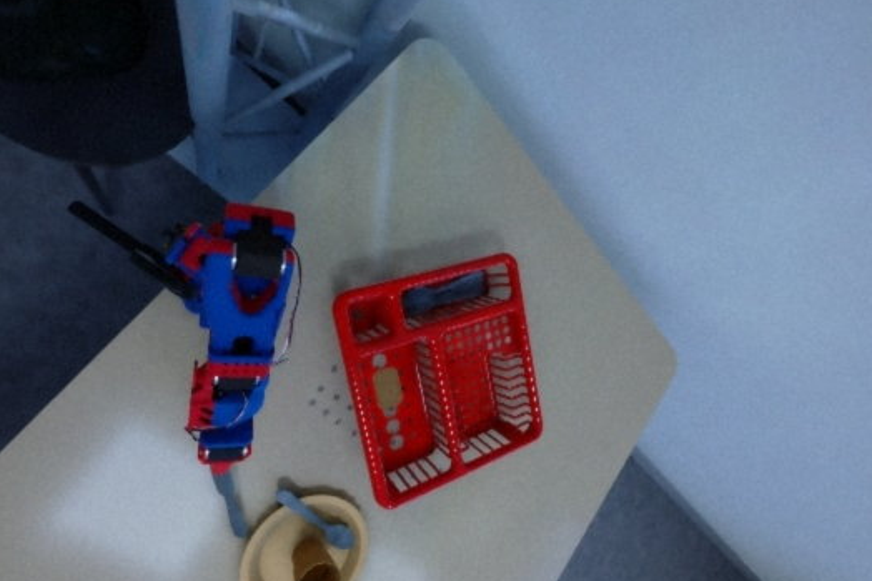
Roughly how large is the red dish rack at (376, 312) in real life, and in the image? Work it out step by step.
Real span ≈ 28.8 cm
Edge pixels: (420, 271), (466, 474)
Span in pixels = √((466 - 420)² + (474 - 271)²) = 208 px
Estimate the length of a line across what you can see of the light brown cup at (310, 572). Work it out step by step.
Real span ≈ 5.7 cm
Edge pixels: (293, 575), (339, 569)
Span in pixels = √((339 - 293)² + (575 - 569)²) = 46 px
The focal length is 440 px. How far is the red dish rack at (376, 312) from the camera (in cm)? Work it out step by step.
Depth = focal length · real span / span in pixels = 440 · 28.8 / 208 = 60.9 cm
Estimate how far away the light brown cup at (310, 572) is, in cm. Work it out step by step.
Depth = focal length · real span / span in pixels = 440 · 5.7 / 46 = 54.5 cm
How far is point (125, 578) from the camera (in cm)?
50.0
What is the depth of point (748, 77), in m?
0.497
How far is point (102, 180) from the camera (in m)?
1.074
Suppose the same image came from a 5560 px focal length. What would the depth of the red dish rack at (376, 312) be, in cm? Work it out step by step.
Depth = focal length · real span / span in pixels = 5560 · 28.8 / 208 = 769.8 cm
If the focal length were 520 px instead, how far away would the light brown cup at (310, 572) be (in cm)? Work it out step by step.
Depth = focal length · real span / span in pixels = 520 · 5.7 / 46 = 64.4 cm
